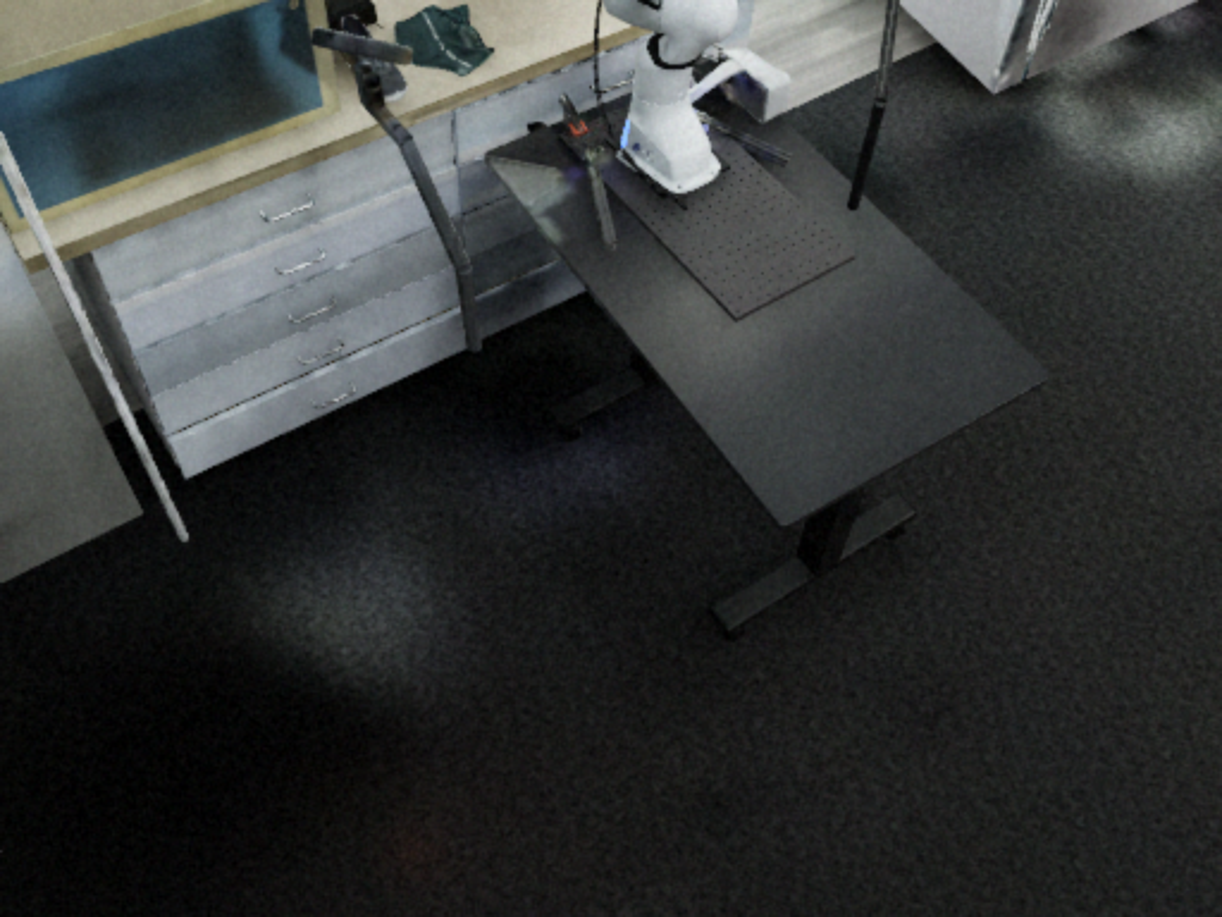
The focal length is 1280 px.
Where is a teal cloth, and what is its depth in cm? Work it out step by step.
Position in the image: (445, 48)
Edges: (423, 9), (462, 76)
Size in the image = √((462 - 423)² + (76 - 9)²) = 78 px
Real size ≈ 16.9 cm
Depth = focal length × real size / size in the image = 1280 × 16.9 / 78 = 277.3 cm
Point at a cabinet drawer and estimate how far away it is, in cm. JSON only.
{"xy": [278, 208], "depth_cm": 256.3}
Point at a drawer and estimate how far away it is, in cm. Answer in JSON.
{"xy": [196, 359], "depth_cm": 270.7}
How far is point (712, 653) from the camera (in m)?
2.869
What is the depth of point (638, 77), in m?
2.486
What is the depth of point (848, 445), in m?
2.282
